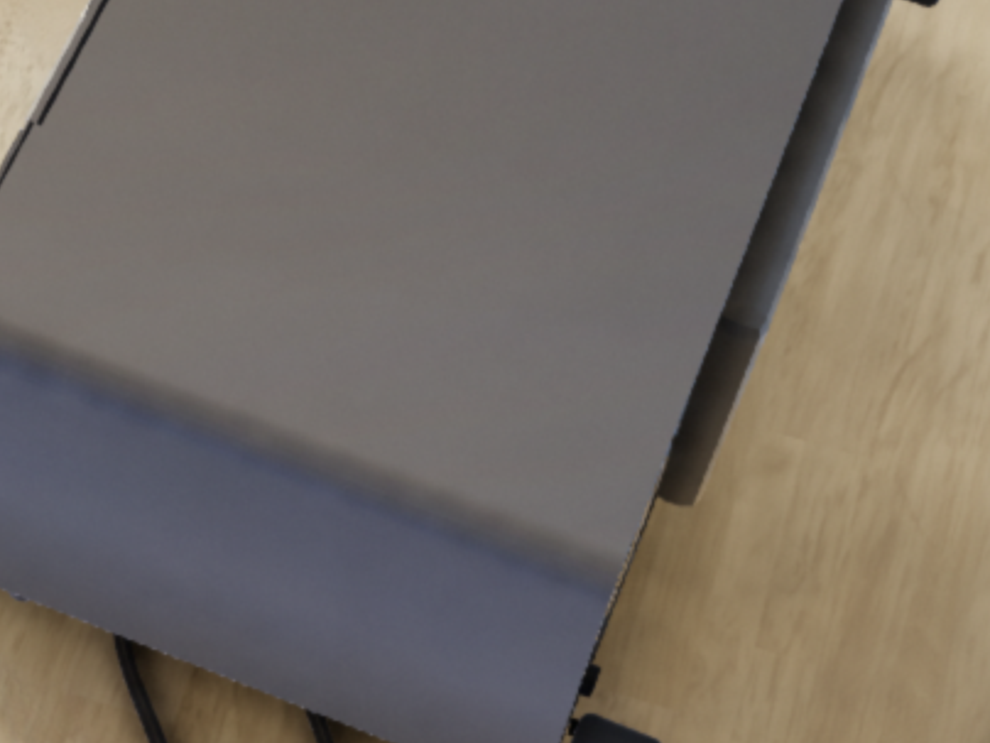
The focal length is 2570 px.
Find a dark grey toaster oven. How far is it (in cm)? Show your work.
Location: (324, 55)
Opposite edges: (73, 31), (773, 312)
Size in pixels = sqrt((773 - 73)^2 + (312 - 31)^2) = 754 px
True size: about 21.7 cm
Depth = focal length * true size / size in pixels = 2570 * 21.7 / 754 = 74.0 cm
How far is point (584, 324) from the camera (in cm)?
70.3
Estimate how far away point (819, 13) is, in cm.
74.7
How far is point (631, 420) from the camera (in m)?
0.691
